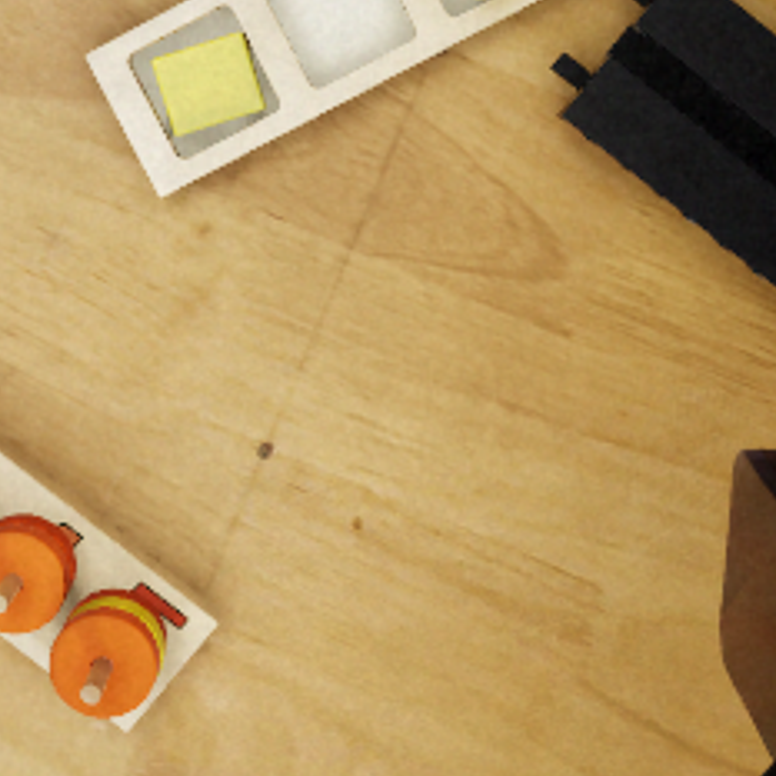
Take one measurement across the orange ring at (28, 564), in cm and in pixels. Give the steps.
True size ≈ 3.9 cm
Edge pixels: (14, 522), (14, 635)
Size in pixels = 635 − 522 = 113 px
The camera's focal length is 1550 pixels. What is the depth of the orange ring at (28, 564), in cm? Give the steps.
Distance = focal length × true size / size in pixels = 1550 × 3.9 / 113 = 53.5 cm
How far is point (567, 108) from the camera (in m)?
0.511
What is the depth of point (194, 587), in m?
0.558
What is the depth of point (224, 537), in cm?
55.4
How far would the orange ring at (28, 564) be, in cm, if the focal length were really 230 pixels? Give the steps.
Distance = focal length × true size / size in pixels = 230 × 3.9 / 113 = 7.9 cm
